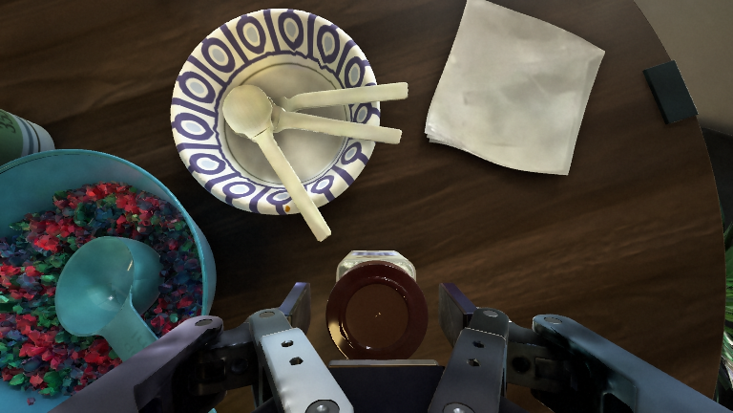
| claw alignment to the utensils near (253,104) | 9 cm to the left, then 12 cm up |
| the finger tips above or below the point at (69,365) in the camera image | above |
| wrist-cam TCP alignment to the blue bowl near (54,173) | 21 cm to the left, then 7 cm up |
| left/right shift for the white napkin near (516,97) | 12 cm to the right |
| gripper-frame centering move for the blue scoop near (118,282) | 18 cm to the left, then 1 cm down |
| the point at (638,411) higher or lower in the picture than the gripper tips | lower |
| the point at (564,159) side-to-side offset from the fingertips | 15 cm to the right |
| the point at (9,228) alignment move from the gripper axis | 25 cm to the left, then 3 cm up |
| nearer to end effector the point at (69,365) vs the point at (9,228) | the point at (69,365) |
